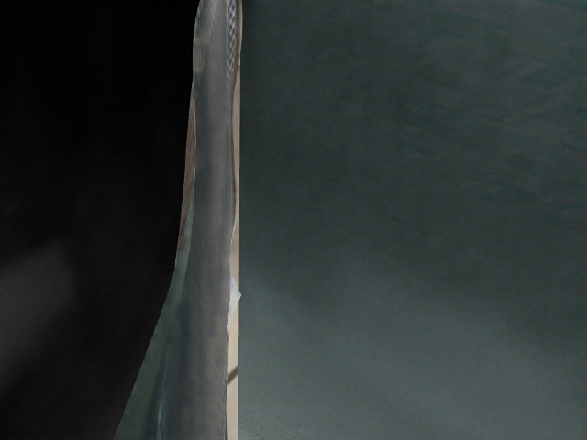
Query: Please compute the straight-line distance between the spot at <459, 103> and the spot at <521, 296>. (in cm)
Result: Around 5.5 centimeters
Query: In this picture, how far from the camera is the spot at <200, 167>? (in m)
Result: Around 0.092 meters
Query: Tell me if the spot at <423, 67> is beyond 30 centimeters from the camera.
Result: No
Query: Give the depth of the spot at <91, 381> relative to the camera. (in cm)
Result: Around 17.0 centimeters
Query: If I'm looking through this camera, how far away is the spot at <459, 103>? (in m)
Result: Around 0.132 meters
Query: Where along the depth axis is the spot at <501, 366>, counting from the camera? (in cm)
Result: Around 16.5 centimeters
